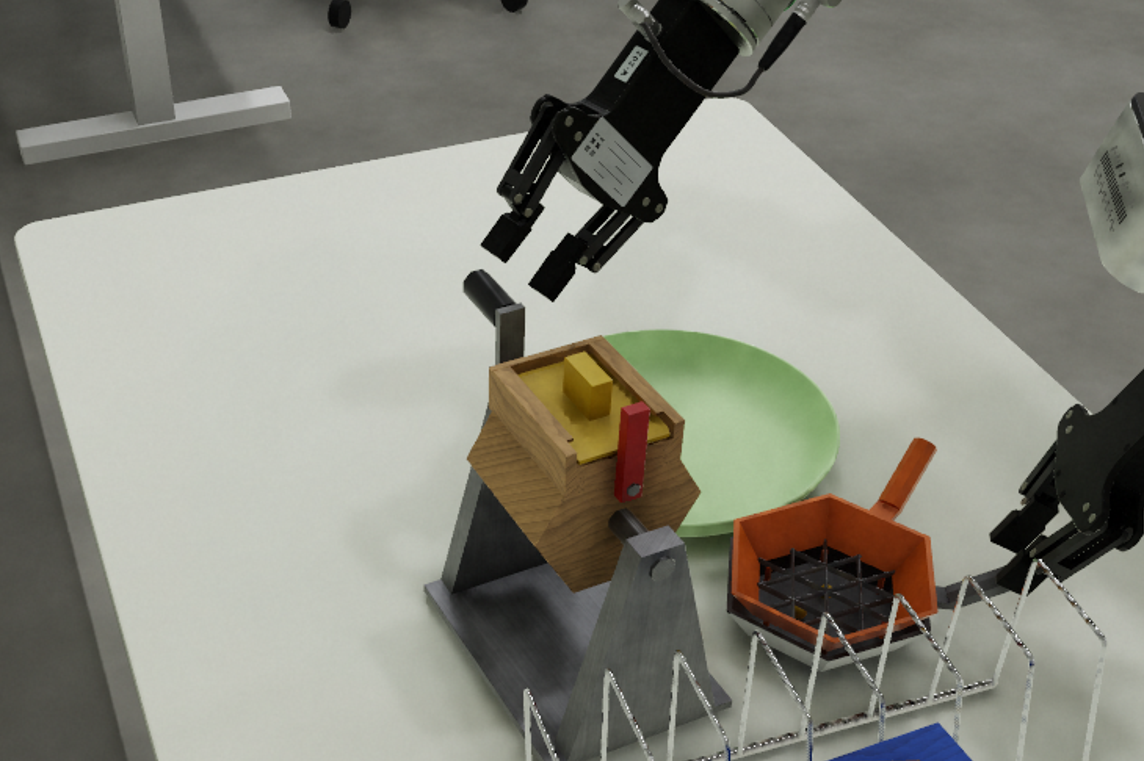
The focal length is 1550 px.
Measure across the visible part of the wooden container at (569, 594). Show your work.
Actual size ~ 19.6 cm
Edges: (535, 354), (593, 757)
Size in pixels = sqrt((593 - 535)**2 + (757 - 354)**2) = 407 px
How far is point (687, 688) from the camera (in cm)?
75.4
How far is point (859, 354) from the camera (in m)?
1.003
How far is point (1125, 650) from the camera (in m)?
0.802
